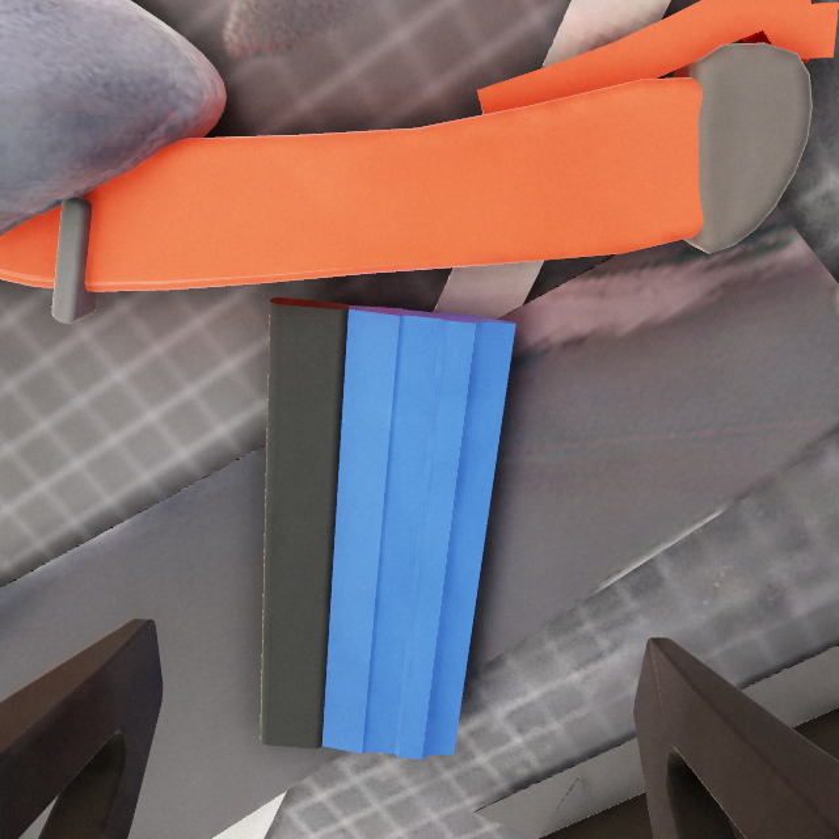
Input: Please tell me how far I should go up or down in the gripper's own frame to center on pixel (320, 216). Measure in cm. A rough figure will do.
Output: up 5 cm
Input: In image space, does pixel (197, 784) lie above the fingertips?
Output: no
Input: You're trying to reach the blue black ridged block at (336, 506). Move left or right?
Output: left
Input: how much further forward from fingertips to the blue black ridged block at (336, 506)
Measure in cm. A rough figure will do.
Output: 4 cm
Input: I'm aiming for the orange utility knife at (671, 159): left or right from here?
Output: right
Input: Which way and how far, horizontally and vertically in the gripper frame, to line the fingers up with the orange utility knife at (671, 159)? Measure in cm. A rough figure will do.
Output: right 4 cm, up 6 cm
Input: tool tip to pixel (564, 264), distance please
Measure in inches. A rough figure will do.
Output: 3 in
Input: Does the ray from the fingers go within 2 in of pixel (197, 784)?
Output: no
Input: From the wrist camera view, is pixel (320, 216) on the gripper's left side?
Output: yes
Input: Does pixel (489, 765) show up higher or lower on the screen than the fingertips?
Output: lower
